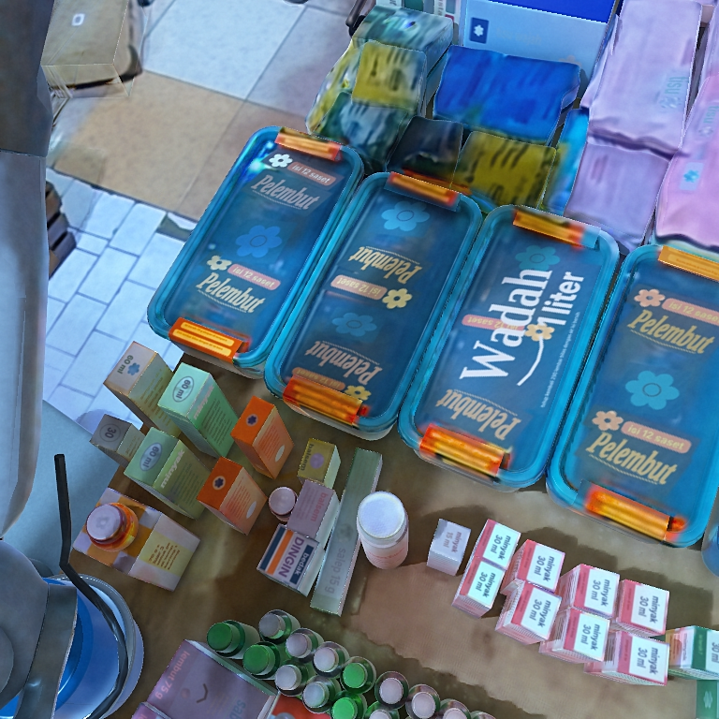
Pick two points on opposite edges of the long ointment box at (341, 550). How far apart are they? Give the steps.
True size ~ 14.0 cm
Opposite edges: (324, 612), (369, 451)
Size in pixels = sqrt((369 - 324)**2 + (612 - 451)**2) = 167 px
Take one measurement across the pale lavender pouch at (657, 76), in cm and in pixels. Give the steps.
True size ~ 8.5 cm
Opposite edges: (603, 66), (690, 83)
Size in pixels = sqrt((690 - 603)**2 + (83 - 66)**2) = 89 px
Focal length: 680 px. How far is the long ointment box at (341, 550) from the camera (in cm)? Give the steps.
Depth = focal length * true size / size in pixels = 680 * 14.0 / 167 = 57.0 cm
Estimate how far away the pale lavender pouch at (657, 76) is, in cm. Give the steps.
Depth = focal length * true size / size in pixels = 680 * 8.5 / 89 = 64.9 cm
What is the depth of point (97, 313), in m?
1.683
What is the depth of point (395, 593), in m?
0.589
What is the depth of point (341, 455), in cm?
64.3
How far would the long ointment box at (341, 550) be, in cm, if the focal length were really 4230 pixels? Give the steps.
Depth = focal length * true size / size in pixels = 4230 * 14.0 / 167 = 354.6 cm
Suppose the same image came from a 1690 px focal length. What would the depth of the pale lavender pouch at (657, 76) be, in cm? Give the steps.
Depth = focal length * true size / size in pixels = 1690 * 8.5 / 89 = 161.4 cm
